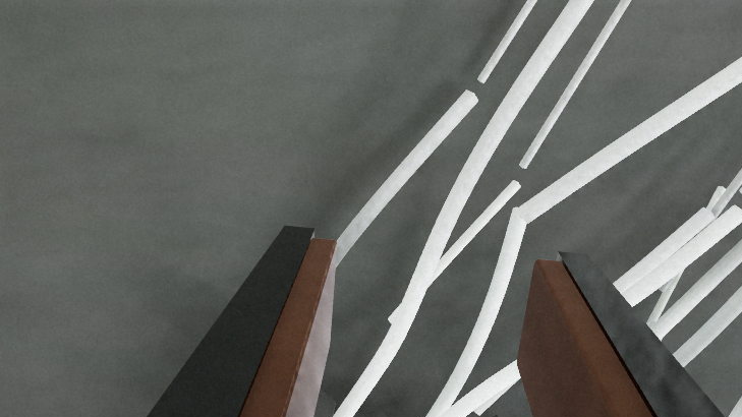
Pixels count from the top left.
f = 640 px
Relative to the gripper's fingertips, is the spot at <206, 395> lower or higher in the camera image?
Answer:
lower
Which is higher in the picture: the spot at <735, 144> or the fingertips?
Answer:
the spot at <735, 144>
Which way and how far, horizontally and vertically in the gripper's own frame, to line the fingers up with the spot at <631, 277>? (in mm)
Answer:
55 to the right, 31 down
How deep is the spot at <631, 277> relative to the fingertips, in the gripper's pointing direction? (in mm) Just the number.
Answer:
79
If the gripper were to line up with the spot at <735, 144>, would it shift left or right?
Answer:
right
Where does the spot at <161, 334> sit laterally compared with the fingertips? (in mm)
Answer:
72 to the left
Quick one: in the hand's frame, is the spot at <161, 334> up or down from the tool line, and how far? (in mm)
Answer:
54 down
